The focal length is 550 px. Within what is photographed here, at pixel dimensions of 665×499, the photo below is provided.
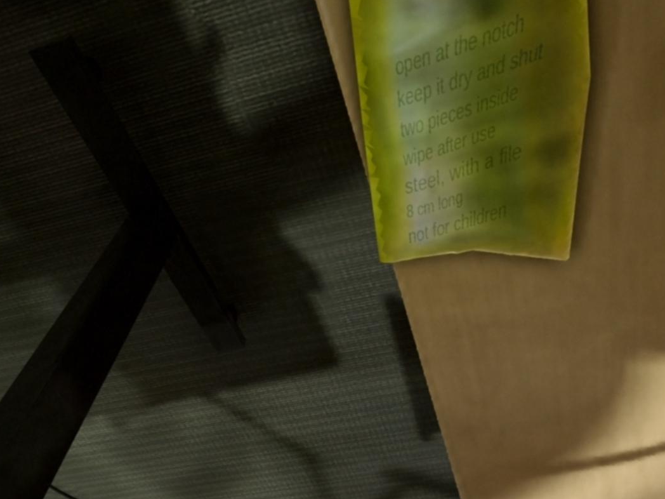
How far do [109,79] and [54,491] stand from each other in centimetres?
135.3

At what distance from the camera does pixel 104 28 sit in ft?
2.924

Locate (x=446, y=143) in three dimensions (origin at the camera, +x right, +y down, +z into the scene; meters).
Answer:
(0.031, -0.029, 0.147)

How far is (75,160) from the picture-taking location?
103.2cm

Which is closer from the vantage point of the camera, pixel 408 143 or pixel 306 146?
pixel 408 143

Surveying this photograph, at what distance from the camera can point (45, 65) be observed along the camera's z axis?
85.9 centimetres

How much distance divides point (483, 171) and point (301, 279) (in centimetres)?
102.1

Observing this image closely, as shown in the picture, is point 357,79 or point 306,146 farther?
point 306,146

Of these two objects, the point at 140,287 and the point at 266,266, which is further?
the point at 266,266

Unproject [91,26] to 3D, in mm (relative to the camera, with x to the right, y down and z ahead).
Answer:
(-387, -358, 890)

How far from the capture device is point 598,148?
0.511ft

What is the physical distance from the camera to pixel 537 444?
23.4 centimetres

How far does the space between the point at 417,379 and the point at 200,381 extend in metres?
0.535

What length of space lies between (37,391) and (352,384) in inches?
32.11

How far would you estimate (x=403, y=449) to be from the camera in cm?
148.1

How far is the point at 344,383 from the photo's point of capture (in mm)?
1341

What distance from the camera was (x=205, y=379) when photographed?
1.362 metres
